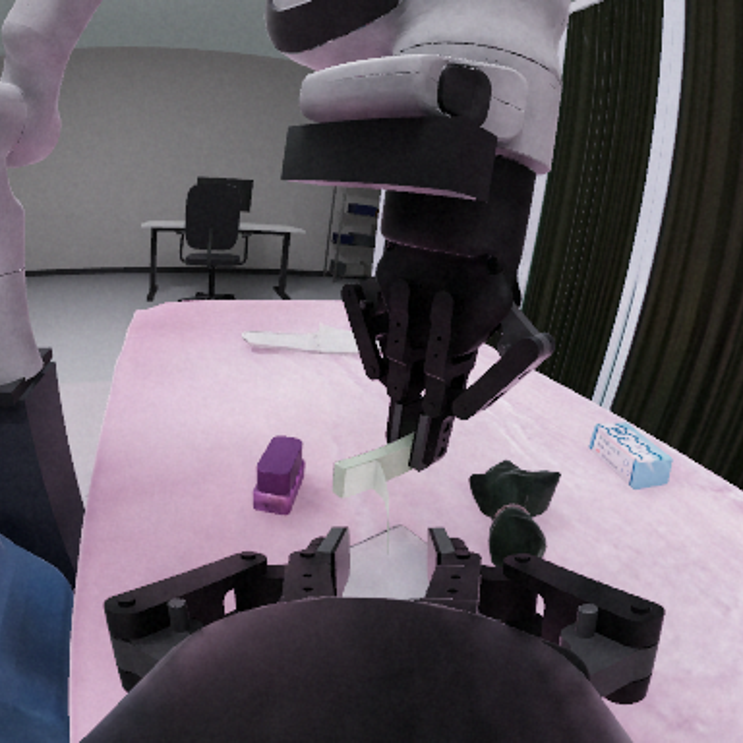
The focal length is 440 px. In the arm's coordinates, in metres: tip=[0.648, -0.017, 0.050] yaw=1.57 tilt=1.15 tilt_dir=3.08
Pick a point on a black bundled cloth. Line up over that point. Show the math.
Black bundled cloth: at (507, 504)
Spot straight below the gripper: (363, 683)
Offset right in the image ~ 0.108 m
Offset up in the image ~ 0.158 m
Image right, in the arm's axes = (cos(yaw), sin(yaw)) = (cos(1.57), sin(1.57)) = (0.001, 1.000)
Image up, in the arm's axes = (-sin(yaw), cos(yaw)) = (-1.000, 0.001)
Move = offset right * image right + offset up * image up = 0.108 * (0.001, 1.000) + 0.158 * (-1.000, 0.001) = (-0.158, 0.108) m
Goal = tip + move = (0.648, -0.017) + (-0.158, 0.108) = (0.490, 0.091) m
Length of the move = sqrt((-0.158)**2 + 0.108**2) = 0.191 m
Lined up before moving (within 0.02 m)? 0.191 >= 0.02, so no
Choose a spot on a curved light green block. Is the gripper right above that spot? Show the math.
Curved light green block: at (387, 457)
Spot straight below the gripper: (363, 683)
Offset right in the image ~ -0.002 m
Offset up in the image ~ 0.073 m
Image right, in the arm's axes = (cos(yaw), sin(yaw)) = (cos(1.57), sin(1.57)) = (0.001, 1.000)
Image up, in the arm's axes = (-sin(yaw), cos(yaw)) = (-1.000, 0.001)
Move = offset right * image right + offset up * image up = -0.002 * (0.001, 1.000) + 0.073 * (-1.000, 0.001) = (-0.073, -0.002) m
Goal = tip + move = (0.648, -0.017) + (-0.073, -0.002) = (0.575, -0.019) m
Length of the move = sqrt((-0.073)**2 + (-0.002)**2) = 0.073 m
Lined up (within 0.02 m)? 0.073 >= 0.02, so no
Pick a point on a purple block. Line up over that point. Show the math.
Purple block: at (283, 449)
Spot straight below the gripper: (363, 683)
Offset right in the image ~ -0.084 m
Offset up in the image ~ 0.181 m
Image right, in the arm's axes = (cos(yaw), sin(yaw)) = (cos(1.57), sin(1.57)) = (0.001, 1.000)
Image up, in the arm's axes = (-sin(yaw), cos(yaw)) = (-1.000, 0.001)
Move = offset right * image right + offset up * image up = -0.084 * (0.001, 1.000) + 0.181 * (-1.000, 0.001) = (-0.181, -0.084) m
Goal = tip + move = (0.648, -0.017) + (-0.181, -0.084) = (0.467, -0.101) m
Length of the move = sqrt((-0.181)**2 + (-0.084)**2) = 0.200 m
Lined up before moving (within 0.02 m)? 0.200 >= 0.02, so no
